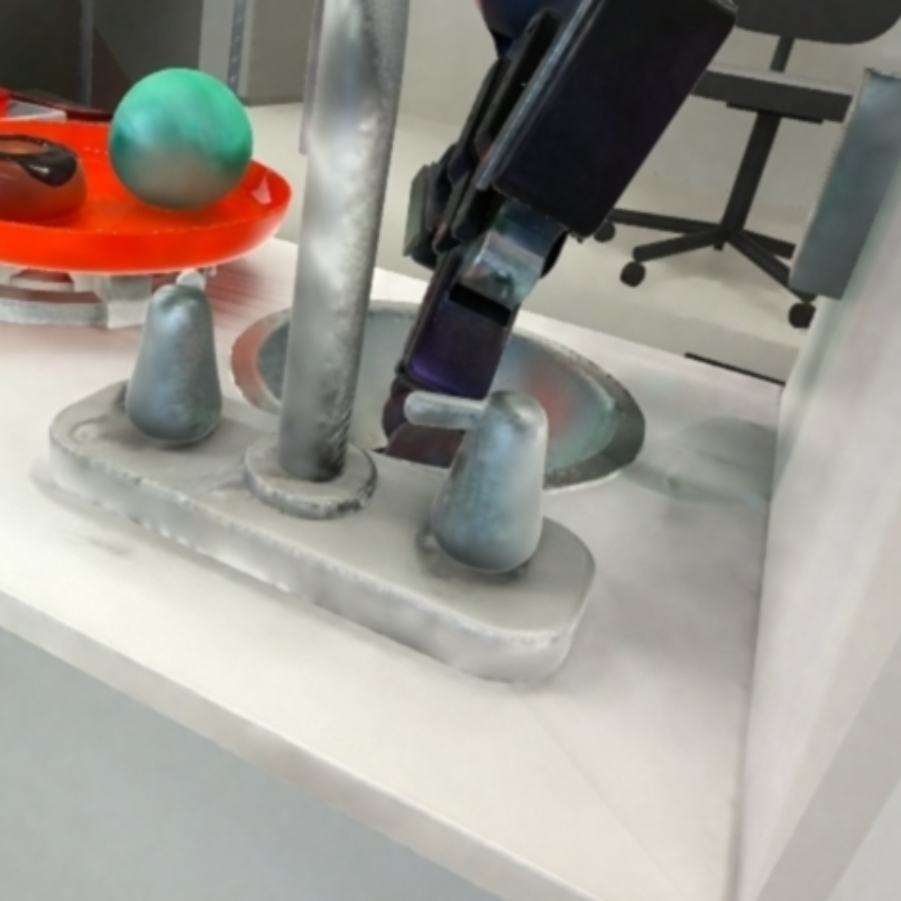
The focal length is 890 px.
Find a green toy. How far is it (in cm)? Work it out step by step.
Pixel: (190, 154)
Edges: (108, 139), (251, 139)
Span in pixels = 251 - 108 = 143 px
Real span: about 6.4 cm
Distance from the camera = focal length * real span / span in pixels = 890 * 6.4 / 143 = 39.8 cm
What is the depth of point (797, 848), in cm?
14.0
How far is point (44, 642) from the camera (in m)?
0.21
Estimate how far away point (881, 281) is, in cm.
23.6
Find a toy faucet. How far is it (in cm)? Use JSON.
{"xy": [285, 526], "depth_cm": 22.5}
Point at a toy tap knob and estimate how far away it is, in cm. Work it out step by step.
Pixel: (499, 484)
Edges: (476, 400), (476, 570)
Span in pixels = 570 - 400 = 170 px
Real span: about 4.2 cm
Distance from the camera = focal length * real span / span in pixels = 890 * 4.2 / 170 = 22.0 cm
